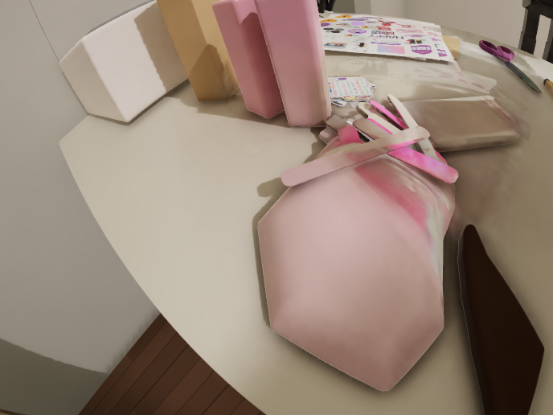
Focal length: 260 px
What distance separates the blotchy white sheet at (403, 67) from the camera, in millimeters? -> 257
please estimate depth for the dark brown slab at (491, 343)
(Unit: millimeters) -> 72
camera to the point at (152, 361) distance pls
(Unit: millimeters) -> 767
How far from the camera would you say the point at (334, 20) is, in millimeters? -> 432
Distance from the cut sticker at (363, 90) to the dark brown slab at (491, 343), in millimeters? -> 237
Pick the nearer of the point at (354, 301) and the cut sticker at (363, 90). -> point at (354, 301)
Estimate the camera's range to the point at (203, 22). (Unit: millimeters) -> 210
